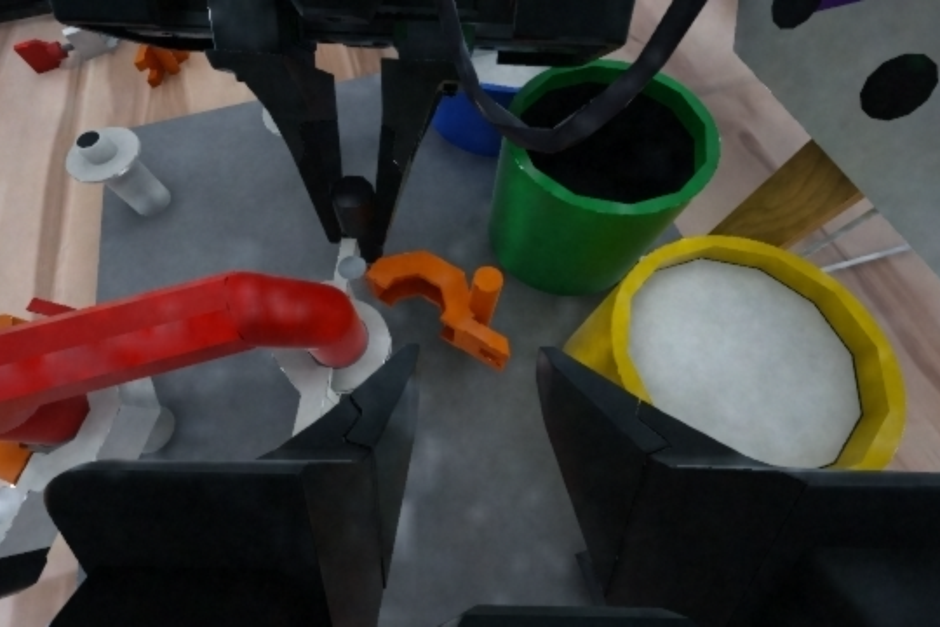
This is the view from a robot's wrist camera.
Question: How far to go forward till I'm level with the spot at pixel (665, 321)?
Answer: 1.3 inches.

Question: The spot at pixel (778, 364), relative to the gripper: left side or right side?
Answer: Right.

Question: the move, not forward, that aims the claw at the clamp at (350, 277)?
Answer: 2.0 inches left; 0.1 inches up.

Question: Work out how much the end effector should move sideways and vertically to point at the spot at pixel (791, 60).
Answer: 4.2 inches right; 3.3 inches up.

